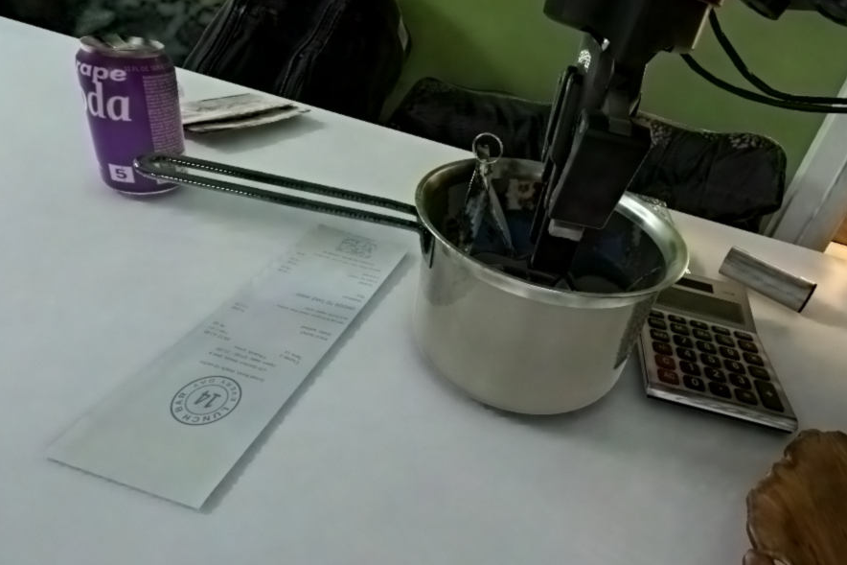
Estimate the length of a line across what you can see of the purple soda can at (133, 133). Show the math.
True size ≈ 13.0 cm
Endpoints: (121, 35), (141, 194)
Size in pixels = √((141 - 121)² + (194 - 35)²) = 160 px
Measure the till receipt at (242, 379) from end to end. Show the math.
True size ≈ 23.7 cm
Endpoints: (118, 481), (405, 247)
Size in pixels = √((405 - 118)² + (481 - 247)²) = 370 px
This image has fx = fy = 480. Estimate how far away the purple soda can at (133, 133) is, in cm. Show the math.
Depth = focal length · true size / size in pixels = 480 · 13.0 / 160 = 39.0 cm
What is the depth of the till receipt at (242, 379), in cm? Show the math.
Depth = focal length · true size / size in pixels = 480 · 23.7 / 370 = 30.7 cm
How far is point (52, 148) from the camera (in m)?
0.46
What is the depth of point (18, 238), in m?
0.34
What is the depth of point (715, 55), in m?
1.05
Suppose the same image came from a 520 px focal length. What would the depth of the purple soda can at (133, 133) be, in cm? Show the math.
Depth = focal length · true size / size in pixels = 520 · 13.0 / 160 = 42.2 cm
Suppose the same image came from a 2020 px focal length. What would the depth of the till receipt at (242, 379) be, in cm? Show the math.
Depth = focal length · true size / size in pixels = 2020 · 23.7 / 370 = 129.4 cm
